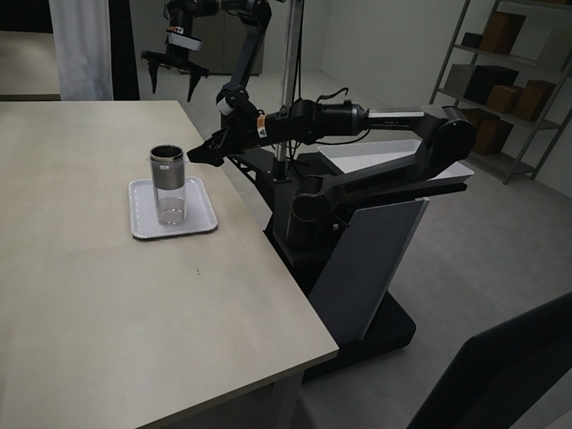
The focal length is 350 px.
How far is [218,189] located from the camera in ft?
3.275

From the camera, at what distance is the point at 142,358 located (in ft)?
1.807

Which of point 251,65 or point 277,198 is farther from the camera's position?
point 251,65

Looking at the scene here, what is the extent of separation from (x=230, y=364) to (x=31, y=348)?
31.1cm

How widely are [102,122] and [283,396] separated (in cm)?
114.5

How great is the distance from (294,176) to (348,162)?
0.806 ft

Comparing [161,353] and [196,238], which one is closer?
[161,353]

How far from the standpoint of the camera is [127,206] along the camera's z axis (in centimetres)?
87.7

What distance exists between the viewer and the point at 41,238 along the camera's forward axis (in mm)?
744

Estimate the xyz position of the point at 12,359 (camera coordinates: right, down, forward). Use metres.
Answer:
(-0.414, 0.219, 0.524)

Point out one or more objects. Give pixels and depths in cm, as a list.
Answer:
- clear plastic pitcher (162, 181): 75.9 cm
- silver metal cup (161, 151): 78.5 cm

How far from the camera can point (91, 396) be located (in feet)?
1.623

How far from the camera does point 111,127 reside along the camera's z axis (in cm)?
125.5

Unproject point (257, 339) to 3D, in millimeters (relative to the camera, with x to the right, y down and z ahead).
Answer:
(-49, 219, 607)

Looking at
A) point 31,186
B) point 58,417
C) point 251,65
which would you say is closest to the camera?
point 58,417

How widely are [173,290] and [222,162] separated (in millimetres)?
264

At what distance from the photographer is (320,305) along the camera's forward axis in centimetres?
114.4

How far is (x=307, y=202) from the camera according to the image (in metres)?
0.670
